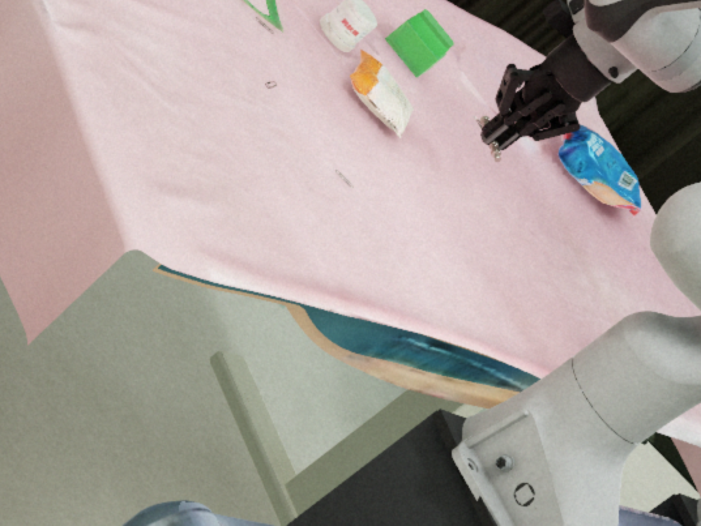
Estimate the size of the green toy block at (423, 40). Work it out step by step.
True size ≈ 6.7 cm
Endpoints: (400, 59), (441, 26)
Apparent size = √((441 − 400)² + (59 − 26)²) = 53 px
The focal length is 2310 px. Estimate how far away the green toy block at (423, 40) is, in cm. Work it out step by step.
Distance = focal length × true size ÷ apparent size = 2310 × 6.7 ÷ 53 = 292.0 cm
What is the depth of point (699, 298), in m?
2.231
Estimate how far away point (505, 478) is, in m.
2.303
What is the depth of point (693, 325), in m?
2.316
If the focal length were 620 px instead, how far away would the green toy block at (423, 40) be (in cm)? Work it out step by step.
Distance = focal length × true size ÷ apparent size = 620 × 6.7 ÷ 53 = 78.4 cm
